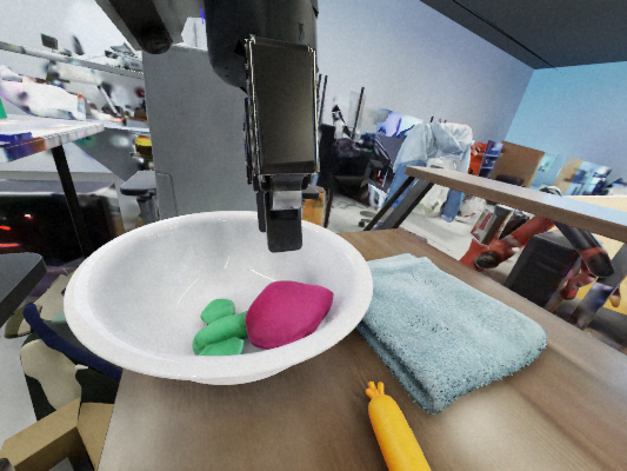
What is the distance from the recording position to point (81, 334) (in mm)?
112

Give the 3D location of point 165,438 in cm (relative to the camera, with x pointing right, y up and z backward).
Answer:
(-8.6, -11.7, -13.8)

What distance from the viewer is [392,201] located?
47.2 cm

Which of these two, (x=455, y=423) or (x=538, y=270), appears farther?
(x=538, y=270)

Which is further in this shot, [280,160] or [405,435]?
[405,435]

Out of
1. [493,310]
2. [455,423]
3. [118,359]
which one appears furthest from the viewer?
[493,310]

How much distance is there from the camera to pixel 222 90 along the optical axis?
23.03 inches

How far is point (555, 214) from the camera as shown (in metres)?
0.255

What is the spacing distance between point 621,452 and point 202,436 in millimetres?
277

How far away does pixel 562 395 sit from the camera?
198 mm

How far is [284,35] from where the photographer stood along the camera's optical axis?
0.443ft

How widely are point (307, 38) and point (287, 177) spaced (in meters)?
0.095

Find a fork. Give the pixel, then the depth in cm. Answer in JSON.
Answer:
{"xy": [384, 415], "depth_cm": 14.7}

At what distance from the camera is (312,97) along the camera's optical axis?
0.371 feet

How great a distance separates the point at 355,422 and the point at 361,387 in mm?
25

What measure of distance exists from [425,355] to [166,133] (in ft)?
2.486

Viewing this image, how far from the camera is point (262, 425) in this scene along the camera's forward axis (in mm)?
150

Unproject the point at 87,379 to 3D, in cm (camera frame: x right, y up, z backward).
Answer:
(-55.9, -35.6, -59.1)

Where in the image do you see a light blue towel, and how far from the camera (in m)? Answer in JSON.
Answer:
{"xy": [433, 324], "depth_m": 0.218}
